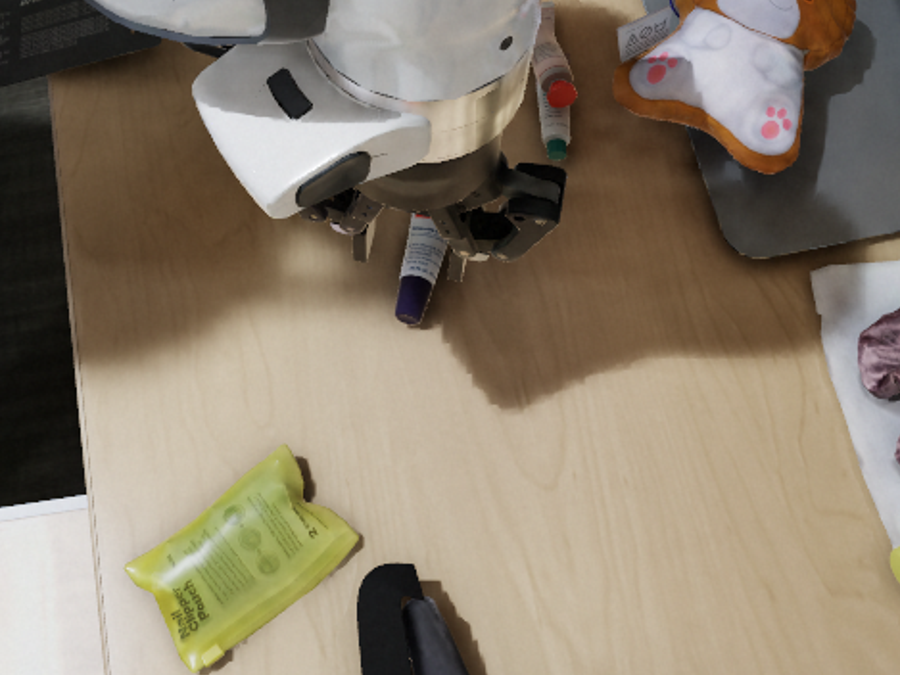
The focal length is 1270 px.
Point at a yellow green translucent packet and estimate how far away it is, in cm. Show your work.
Position in the image: (279, 549)
Edges: (163, 619), (314, 504)
Size in pixels = √((314 - 163)² + (619 - 504)²) = 190 px
Physical size ≈ 8.8 cm
Distance from the camera = focal length × physical size / size in pixels = 1270 × 8.8 / 190 = 58.8 cm
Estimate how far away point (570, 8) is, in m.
0.76
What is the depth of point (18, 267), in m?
1.54
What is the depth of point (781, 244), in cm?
67.5
